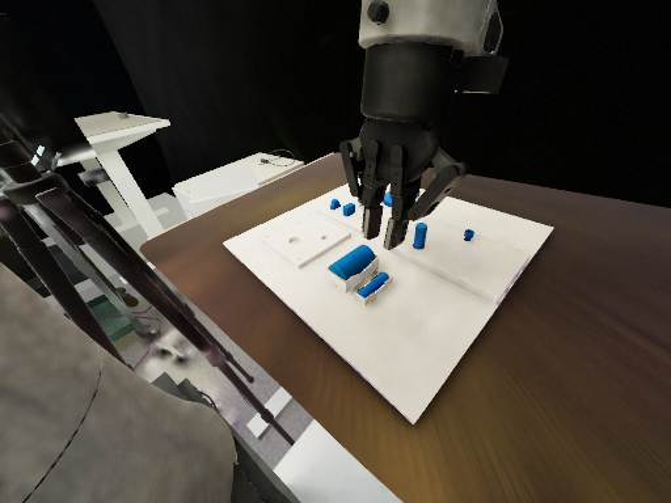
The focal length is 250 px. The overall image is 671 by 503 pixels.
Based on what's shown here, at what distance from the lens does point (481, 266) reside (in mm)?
325

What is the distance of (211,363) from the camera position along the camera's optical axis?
54.4 cm

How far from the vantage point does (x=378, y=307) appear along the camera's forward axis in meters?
0.305

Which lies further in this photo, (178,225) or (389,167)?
(178,225)

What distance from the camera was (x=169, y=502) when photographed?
135 mm

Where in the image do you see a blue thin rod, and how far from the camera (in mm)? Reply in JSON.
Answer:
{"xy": [379, 282], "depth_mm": 318}

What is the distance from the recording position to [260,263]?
38.7 cm

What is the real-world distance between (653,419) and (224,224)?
0.592 metres

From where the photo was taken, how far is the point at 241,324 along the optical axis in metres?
0.309

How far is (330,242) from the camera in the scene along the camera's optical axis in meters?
0.400

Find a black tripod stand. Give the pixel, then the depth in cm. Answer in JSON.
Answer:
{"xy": [100, 239], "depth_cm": 36.4}

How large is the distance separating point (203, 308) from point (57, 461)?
0.253m

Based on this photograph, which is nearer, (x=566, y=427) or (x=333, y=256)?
(x=566, y=427)

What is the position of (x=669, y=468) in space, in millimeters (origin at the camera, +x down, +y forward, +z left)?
(154, 181, -238)

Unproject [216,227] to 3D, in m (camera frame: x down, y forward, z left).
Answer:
(-0.048, 0.497, 0.232)

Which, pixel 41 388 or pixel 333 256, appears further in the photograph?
pixel 333 256

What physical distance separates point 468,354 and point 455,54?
0.262m

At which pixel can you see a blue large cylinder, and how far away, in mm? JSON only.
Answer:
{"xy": [351, 266], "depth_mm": 323}

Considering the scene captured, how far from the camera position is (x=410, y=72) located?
177 mm

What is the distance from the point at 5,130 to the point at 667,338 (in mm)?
1537
